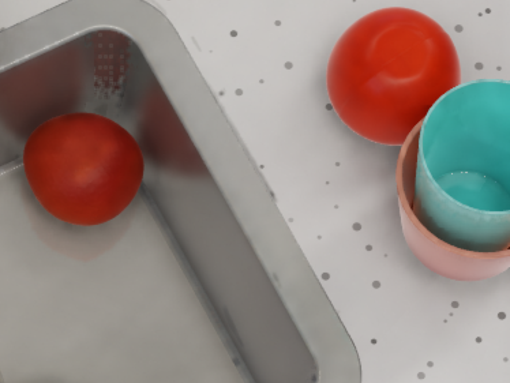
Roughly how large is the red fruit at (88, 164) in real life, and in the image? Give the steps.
Actual size ~ 4.3 cm
Edges: (32, 193), (136, 141)
Size in pixels = sqrt((136 - 32)**2 + (193 - 141)**2) = 116 px
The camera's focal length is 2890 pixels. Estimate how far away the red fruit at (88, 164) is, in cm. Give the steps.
Distance from the camera = focal length * actual size / size in pixels = 2890 * 4.3 / 116 = 107.1 cm
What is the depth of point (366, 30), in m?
1.002
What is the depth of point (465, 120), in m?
0.984
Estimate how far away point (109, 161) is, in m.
1.057
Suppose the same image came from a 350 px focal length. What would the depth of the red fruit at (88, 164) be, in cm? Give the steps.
Distance from the camera = focal length * actual size / size in pixels = 350 * 4.3 / 116 = 13.0 cm
